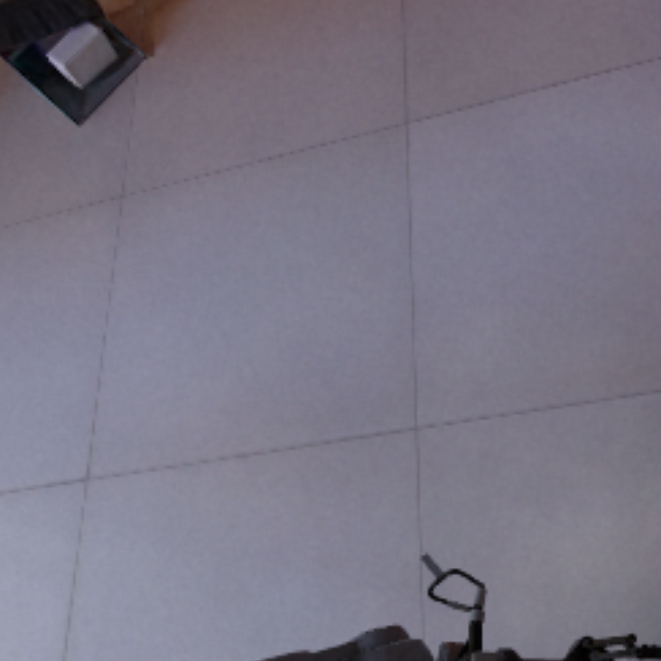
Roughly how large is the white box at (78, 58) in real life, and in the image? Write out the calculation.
Physical size: about 12.8 cm
Endpoints: (62, 75), (105, 32)
Size in the image = sqrt((105 - 62)^2 + (75 - 32)^2) = 61 px
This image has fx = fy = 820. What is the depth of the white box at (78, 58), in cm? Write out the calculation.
Depth = focal length * physical size / size in the image = 820 * 12.8 / 61 = 172.1 cm
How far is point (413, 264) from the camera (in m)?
1.377
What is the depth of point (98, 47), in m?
1.747
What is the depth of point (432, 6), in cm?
157.2
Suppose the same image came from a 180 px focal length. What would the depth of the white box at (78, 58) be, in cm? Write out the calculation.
Depth = focal length * physical size / size in the image = 180 * 12.8 / 61 = 37.8 cm
